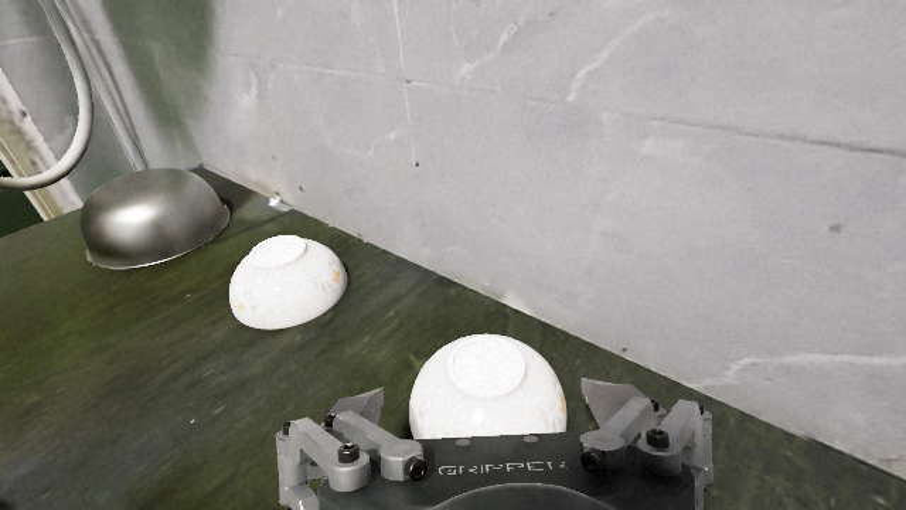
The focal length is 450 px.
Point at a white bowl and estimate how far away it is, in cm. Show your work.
Pixel: (271, 295)
Edges: (232, 308), (336, 256)
Size in pixels = √((336 − 232)² + (308 − 256)²) = 116 px
Actual size ≈ 8.2 cm
Depth = focal length × actual size / size in pixels = 450 × 8.2 / 116 = 31.8 cm
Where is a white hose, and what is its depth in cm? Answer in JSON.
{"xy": [47, 176], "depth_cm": 58.3}
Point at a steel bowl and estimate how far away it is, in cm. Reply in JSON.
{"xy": [153, 231], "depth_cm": 38.2}
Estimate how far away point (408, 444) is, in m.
0.119
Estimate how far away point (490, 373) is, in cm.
22.9
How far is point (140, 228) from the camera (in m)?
0.378
